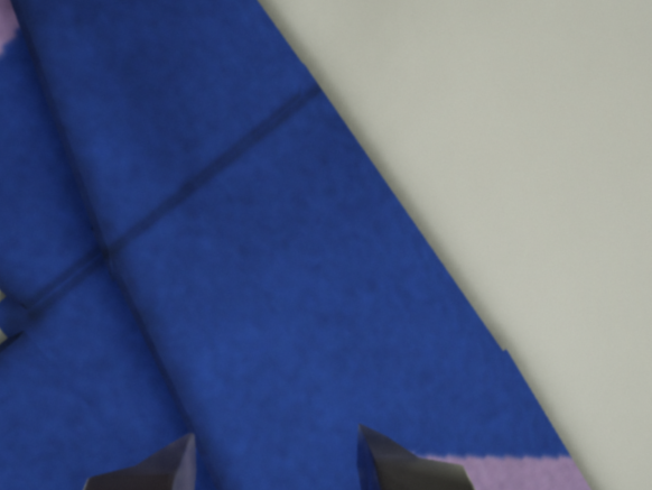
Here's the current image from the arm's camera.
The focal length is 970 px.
i need the depth for the spot at pixel (282, 342)
Round it. Spell it out.
twenty-one centimetres

Along the viewing direction, how far away is the spot at pixel (375, 286)? Round it. Spell it out.
twenty-two centimetres

What's the range from the camera to the spot at pixel (316, 165)? Round it. Spell it out.
twenty-two centimetres

The spot at pixel (156, 73) — depth? Round it. Spell it out.
twenty centimetres

Please tell me the depth of the spot at pixel (262, 295) as seen from the camera. Round it. Spell it out.
twenty-one centimetres

Give me the range from the camera to the spot at pixel (340, 293). Round it. Spell it out.
twenty-two centimetres

what is distance of the spot at pixel (303, 102) to the camera
Round it. Spell it out.
twenty-two centimetres

